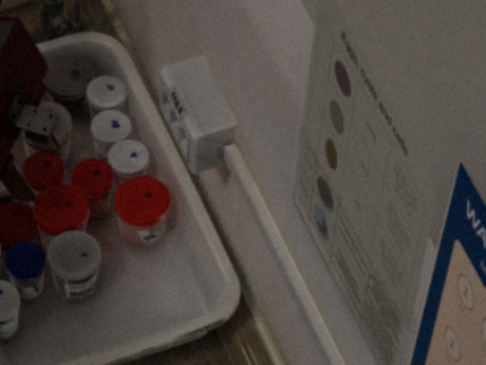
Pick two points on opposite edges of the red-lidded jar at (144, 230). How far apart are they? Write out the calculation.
True size ~ 4.5 cm
Opposite edges: (120, 230), (164, 231)
Size in pixels = sqrt((164 - 120)**2 + (231 - 230)**2) = 44 px
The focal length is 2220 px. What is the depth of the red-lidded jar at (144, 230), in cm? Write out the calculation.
Distance from the camera = focal length * true size / size in pixels = 2220 * 4.5 / 44 = 227.0 cm
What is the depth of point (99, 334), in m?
2.207
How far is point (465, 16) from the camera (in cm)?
145.9
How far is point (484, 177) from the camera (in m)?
1.509
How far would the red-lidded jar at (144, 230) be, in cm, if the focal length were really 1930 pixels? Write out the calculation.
Distance from the camera = focal length * true size / size in pixels = 1930 * 4.5 / 44 = 197.4 cm
